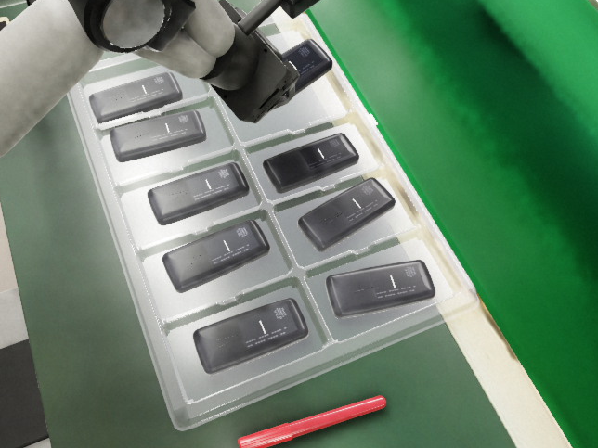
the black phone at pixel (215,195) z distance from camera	598 mm
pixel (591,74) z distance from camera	754 mm
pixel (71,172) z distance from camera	622 mm
